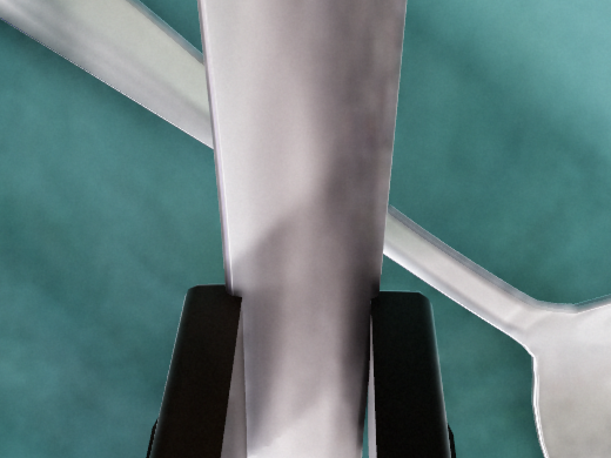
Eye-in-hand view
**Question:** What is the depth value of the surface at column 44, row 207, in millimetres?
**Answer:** 188 millimetres.

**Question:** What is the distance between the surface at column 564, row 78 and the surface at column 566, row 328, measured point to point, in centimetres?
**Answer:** 5.2 centimetres.

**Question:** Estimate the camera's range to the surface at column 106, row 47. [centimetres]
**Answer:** 15.3 centimetres.

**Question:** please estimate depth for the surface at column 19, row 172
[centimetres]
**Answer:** 18.4 centimetres.

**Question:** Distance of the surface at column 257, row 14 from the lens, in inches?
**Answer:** 3.7 inches.

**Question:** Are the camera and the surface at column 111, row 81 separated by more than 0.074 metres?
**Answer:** Yes.

